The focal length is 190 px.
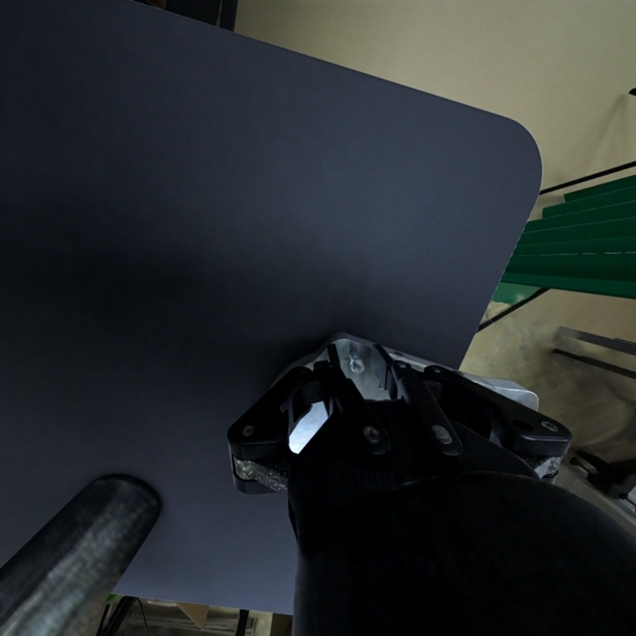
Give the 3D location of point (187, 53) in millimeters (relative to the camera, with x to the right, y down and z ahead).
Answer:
(-95, -193, 139)

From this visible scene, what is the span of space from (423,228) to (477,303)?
0.093 metres

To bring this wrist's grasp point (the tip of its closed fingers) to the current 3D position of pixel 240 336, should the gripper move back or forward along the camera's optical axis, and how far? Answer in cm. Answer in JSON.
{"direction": "forward", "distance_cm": 2.3}

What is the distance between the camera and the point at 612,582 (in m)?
0.023

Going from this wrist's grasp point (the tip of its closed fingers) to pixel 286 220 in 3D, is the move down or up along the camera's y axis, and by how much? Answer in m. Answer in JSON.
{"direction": "up", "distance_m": 0.117}

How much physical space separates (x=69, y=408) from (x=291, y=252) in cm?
30.2

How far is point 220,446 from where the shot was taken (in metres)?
0.227

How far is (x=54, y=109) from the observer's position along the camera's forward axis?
146 mm

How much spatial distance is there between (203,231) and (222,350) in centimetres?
11.4

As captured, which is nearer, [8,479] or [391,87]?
[391,87]

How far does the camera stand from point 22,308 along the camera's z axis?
0.184 meters

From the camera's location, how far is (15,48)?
13.7 cm

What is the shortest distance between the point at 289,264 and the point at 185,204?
0.327ft

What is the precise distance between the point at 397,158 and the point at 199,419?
324 mm

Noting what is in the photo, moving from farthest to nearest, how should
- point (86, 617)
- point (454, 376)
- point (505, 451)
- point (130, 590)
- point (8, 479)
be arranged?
1. point (130, 590)
2. point (8, 479)
3. point (86, 617)
4. point (454, 376)
5. point (505, 451)

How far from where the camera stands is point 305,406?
11.8 centimetres

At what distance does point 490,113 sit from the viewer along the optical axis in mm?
149

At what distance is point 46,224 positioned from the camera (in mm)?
166

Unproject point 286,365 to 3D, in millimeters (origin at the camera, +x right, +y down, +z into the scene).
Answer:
(-33, 50, 202)

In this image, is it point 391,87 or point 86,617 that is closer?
point 391,87

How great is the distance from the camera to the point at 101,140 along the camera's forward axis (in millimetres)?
151

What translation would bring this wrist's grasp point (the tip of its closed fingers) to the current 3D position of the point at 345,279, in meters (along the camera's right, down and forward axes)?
(-0.005, -0.068, 0.010)

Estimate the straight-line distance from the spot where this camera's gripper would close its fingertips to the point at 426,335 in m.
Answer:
0.085

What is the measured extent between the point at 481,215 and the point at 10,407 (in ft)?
1.710

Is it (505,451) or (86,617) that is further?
(86,617)

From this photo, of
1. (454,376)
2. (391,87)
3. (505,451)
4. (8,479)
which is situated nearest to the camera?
(505,451)

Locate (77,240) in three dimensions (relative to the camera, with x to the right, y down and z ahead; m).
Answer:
(-0.213, -0.069, 0.169)
